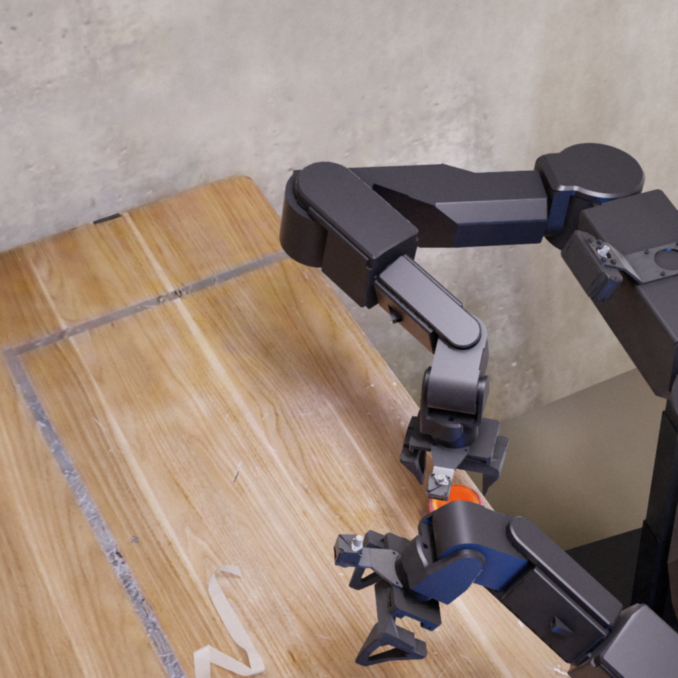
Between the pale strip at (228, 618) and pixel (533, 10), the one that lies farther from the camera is pixel (533, 10).
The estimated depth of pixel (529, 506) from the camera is 316 cm.
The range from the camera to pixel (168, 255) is 243 cm.
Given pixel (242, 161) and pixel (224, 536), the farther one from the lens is pixel (242, 161).
